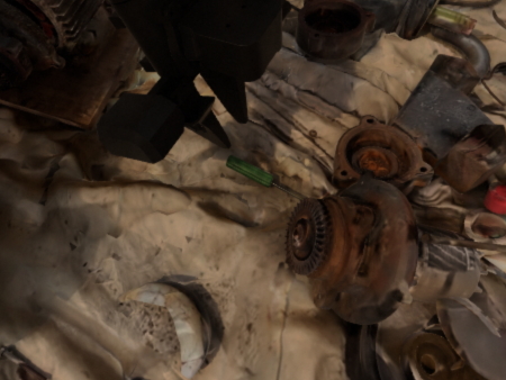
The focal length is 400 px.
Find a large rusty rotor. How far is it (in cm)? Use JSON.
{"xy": [344, 249], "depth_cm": 29.6}
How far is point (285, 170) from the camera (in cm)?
42.5
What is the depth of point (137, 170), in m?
0.44
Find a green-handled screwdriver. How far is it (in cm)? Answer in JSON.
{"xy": [254, 175], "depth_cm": 40.6}
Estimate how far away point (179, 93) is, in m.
0.29
